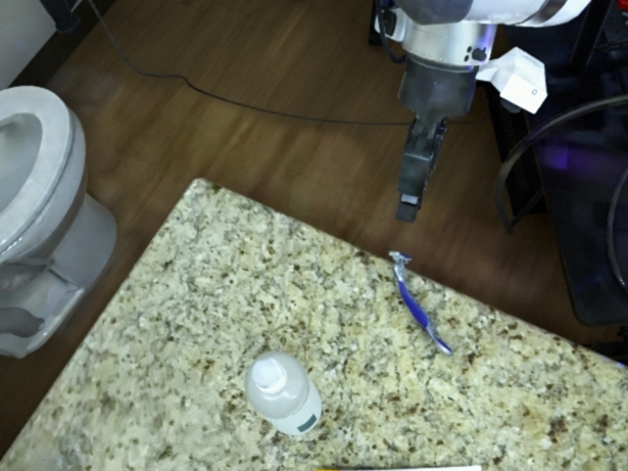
From the camera's viewpoint, the farther of the razor located at column 417, row 314 and the translucent bottle located at column 299, row 404 is the razor.
Between the toilet seat located at column 3, row 104 and pixel column 189, row 16, the one that comes first in depth is the toilet seat located at column 3, row 104.
From the lens, pixel column 134, row 119 is about 190 cm away.
